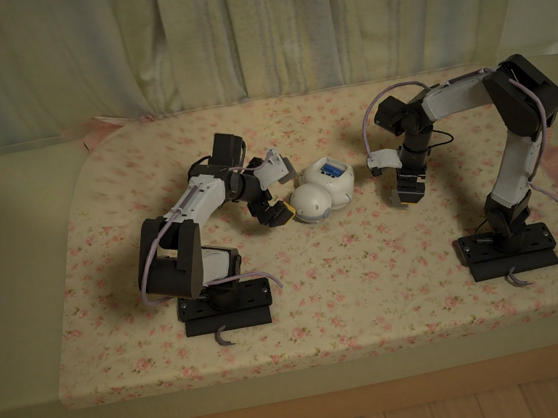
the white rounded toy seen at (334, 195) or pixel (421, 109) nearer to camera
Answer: pixel (421, 109)
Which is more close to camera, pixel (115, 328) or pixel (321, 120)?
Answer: pixel (115, 328)
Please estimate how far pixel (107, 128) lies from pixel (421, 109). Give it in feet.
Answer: 2.9 feet
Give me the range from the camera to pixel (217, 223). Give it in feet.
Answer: 5.2 feet
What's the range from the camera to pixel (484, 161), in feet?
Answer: 5.3 feet
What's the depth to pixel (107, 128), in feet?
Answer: 5.9 feet
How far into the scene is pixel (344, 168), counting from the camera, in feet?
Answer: 5.2 feet
